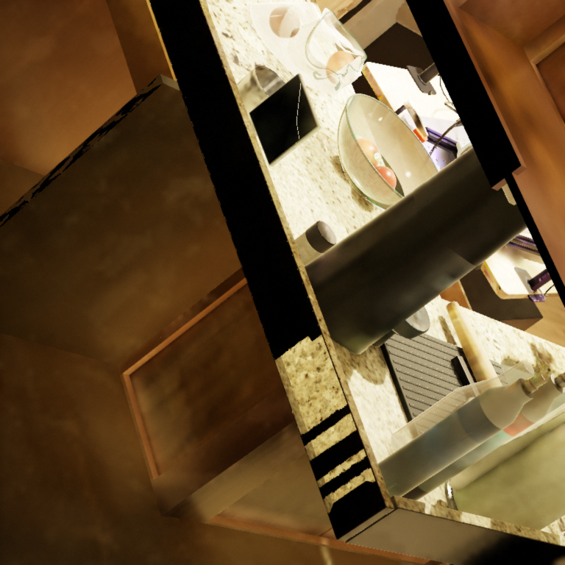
Question: Pick the nearer of the small container seen at column 315, row 245 and the rolling pin seen at column 469, row 343.
Answer: The small container

Question: Estimate the true distance between the rolling pin seen at column 469, row 343 and the surface at column 76, row 138.
Answer: Approximately 1.23 m

Question: Estimate how far from the lens the surface at column 209, row 312 is.
Answer: Approximately 3.78 m

Question: Can you tell how far the surface at column 104, row 229 is from the camera?
Answer: Approximately 3.45 m

